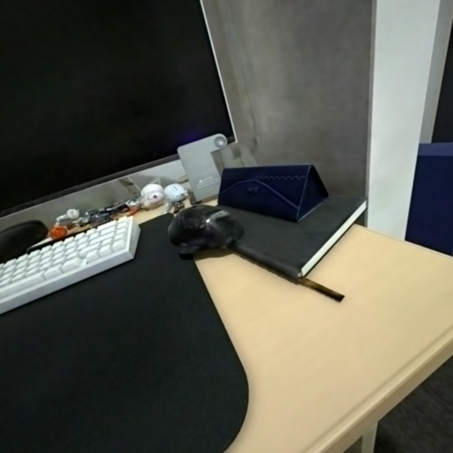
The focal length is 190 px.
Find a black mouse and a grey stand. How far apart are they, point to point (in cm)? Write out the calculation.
Black mouse: at (224, 233), depth ≈ 22.2 cm
Grey stand: at (203, 172), depth ≈ 43.0 cm
Gap across the image ≈ 13.6 cm
Depth gap = 43.0 − 22.2 = 20.8 cm
Straight-line distance = √(gap across the image² + depth gap²) = √(13.6² + 20.8²) = 24.9 cm
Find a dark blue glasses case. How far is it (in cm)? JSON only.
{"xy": [284, 198], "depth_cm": 23.8}
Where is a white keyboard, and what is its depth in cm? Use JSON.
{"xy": [33, 285], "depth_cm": 27.1}
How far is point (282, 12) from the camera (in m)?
0.33
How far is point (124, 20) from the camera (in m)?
0.38
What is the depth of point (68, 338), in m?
0.19
